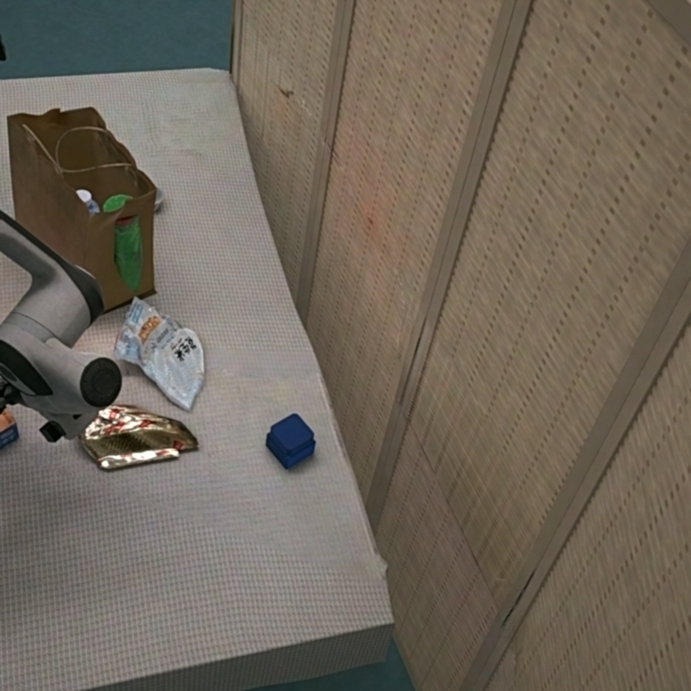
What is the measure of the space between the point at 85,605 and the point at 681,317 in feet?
3.245

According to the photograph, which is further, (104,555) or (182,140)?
(182,140)

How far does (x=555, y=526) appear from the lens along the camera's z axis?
1.452 metres

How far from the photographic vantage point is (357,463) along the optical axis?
226.0 cm

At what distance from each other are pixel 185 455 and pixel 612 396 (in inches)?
30.84

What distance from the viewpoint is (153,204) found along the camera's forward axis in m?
1.760

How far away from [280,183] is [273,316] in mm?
465

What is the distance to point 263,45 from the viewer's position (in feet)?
6.993

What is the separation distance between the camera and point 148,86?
2.318 metres

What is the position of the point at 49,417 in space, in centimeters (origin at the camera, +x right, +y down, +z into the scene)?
(-43.7, 10.6, 145.6)

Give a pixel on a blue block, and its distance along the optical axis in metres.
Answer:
(292, 432), 1.700 metres

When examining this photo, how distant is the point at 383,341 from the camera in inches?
76.44

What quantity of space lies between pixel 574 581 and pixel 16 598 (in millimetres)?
840

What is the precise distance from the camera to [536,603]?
1.546 m

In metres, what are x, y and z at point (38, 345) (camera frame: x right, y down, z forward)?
(-0.410, 0.000, 1.319)

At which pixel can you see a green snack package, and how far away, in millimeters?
(127,272), 1858 millimeters

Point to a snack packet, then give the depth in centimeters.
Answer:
[167,343], 181.8 centimeters

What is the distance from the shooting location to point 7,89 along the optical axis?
2248 millimetres

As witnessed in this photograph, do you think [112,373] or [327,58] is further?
[327,58]

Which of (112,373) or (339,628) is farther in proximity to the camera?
(339,628)
